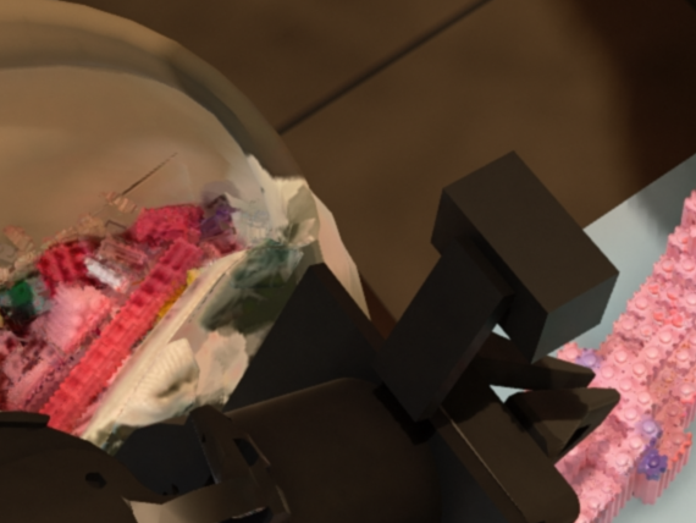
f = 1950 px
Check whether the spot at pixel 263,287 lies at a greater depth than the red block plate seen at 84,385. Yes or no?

No.

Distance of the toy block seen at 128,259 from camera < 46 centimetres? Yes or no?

No.

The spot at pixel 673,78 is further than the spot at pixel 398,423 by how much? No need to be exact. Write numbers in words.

One hundred seven centimetres.

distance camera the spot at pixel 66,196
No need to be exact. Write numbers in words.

Ninety-two centimetres.

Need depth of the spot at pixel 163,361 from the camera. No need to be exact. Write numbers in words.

Sixty-five centimetres.

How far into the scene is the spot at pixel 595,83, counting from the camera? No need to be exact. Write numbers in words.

One hundred fifty-nine centimetres.

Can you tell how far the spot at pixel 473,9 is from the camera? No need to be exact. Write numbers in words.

One hundred sixty-three centimetres.

